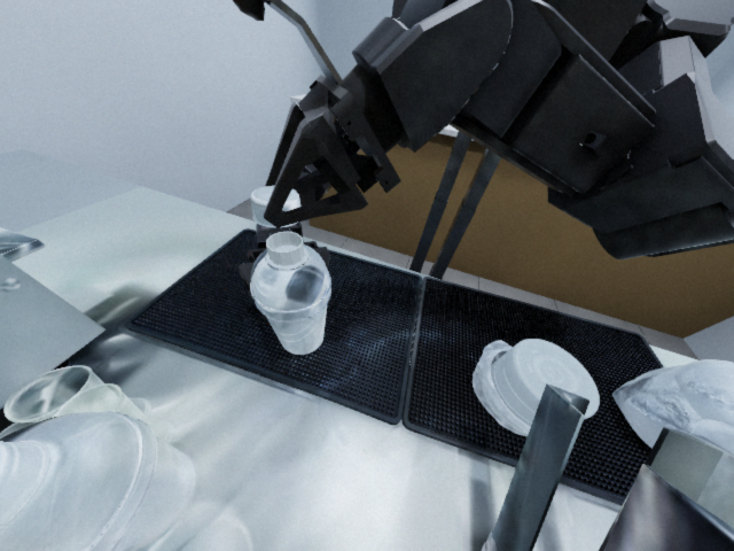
Input: What's the as-the-crow-flies distance from the clear shaker at pixel column 299, row 320 to the small clear measuring cups at pixel column 29, row 400?
Output: 25.1 centimeters
Input: Is the small clear measuring cups at pixel column 29, row 400 more than 10 centimeters from where the picture was taken? (yes/no)
Output: Yes
Input: What distance is the spot at column 689, row 533 from the camera at?
Output: 9.6 centimeters
Input: How far off is the spot at column 250, row 304 from whoever took this picture?
Output: 41.1 centimeters
Input: Compute the depth of the clear shaker at pixel column 299, row 320 in camera coordinates.
Output: 25.3 centimeters
Input: Is the spot at column 443, row 264 in excess of 50 centimeters from the lens? (yes/no)
Output: Yes
Input: For the log: distance between the spot at column 250, row 304 and the spot at column 565, row 379?
Output: 48.6 centimeters
